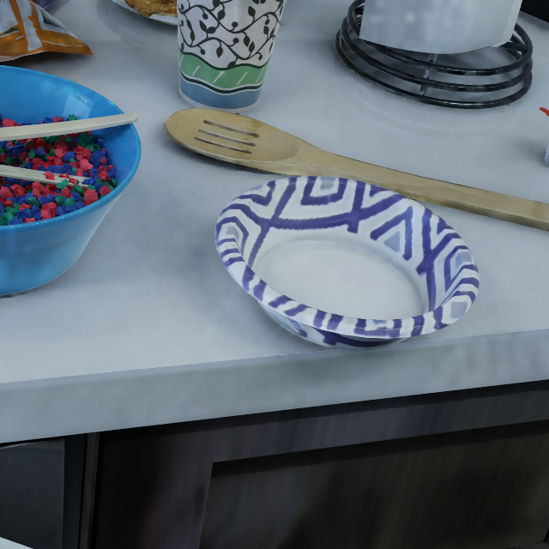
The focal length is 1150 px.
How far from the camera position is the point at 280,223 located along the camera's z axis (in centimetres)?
69.5

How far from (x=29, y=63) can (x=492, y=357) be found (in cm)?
40.9

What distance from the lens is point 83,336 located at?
613mm

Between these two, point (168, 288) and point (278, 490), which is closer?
point (168, 288)

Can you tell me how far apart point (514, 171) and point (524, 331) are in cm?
18.6

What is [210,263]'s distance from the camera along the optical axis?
26.85 inches

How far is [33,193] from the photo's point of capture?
2.071 feet

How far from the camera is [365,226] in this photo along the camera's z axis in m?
0.71

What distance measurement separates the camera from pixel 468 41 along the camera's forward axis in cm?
88.2

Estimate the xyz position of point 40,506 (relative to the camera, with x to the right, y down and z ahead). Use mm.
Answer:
(-129, 128, 634)

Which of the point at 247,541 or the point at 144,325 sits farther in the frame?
the point at 247,541

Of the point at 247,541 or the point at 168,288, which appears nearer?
the point at 168,288

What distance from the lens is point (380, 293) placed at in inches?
26.76

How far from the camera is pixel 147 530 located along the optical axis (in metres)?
0.70

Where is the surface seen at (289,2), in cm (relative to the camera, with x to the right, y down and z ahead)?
(1.3, -24.0, 101.0)

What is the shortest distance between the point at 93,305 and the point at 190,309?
54 millimetres

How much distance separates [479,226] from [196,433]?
24.1 centimetres
